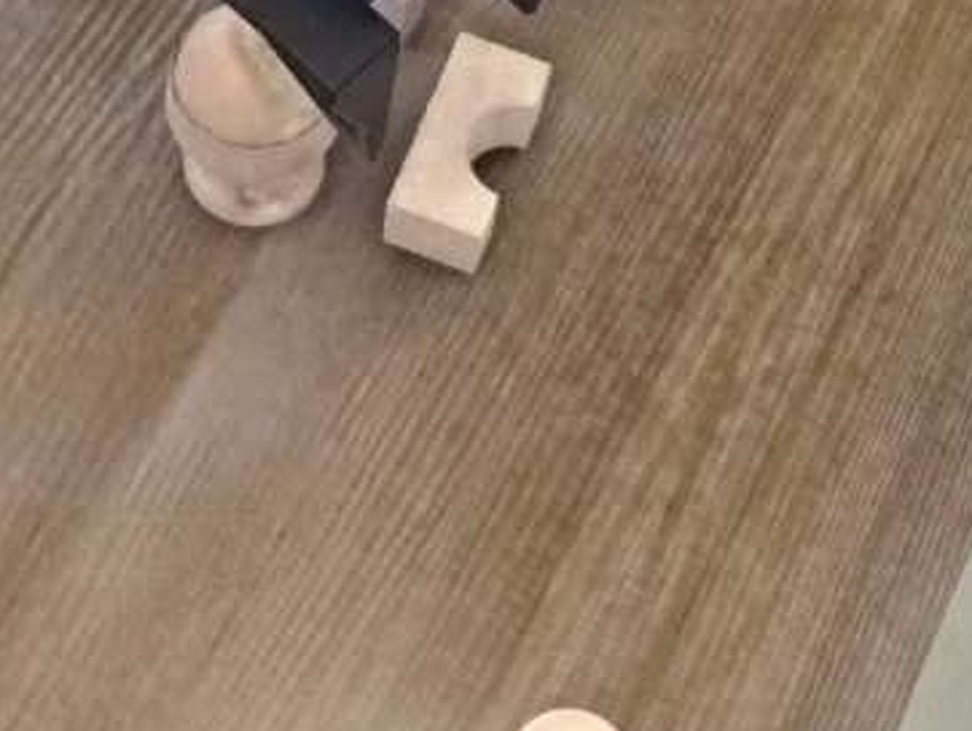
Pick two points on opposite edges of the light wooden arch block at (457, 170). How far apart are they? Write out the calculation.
Actual size: about 6.7 cm
Edge pixels: (423, 255), (507, 48)
Size in pixels = sqrt((507 - 423)^2 + (255 - 48)^2) = 223 px
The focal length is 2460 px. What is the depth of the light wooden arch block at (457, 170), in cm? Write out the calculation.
Distance = focal length * actual size / size in pixels = 2460 * 6.7 / 223 = 73.9 cm
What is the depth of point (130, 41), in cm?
75.3
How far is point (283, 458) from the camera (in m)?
0.711
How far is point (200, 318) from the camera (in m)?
0.723
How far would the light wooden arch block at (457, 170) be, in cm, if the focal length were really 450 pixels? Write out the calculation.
Distance = focal length * actual size / size in pixels = 450 * 6.7 / 223 = 13.5 cm
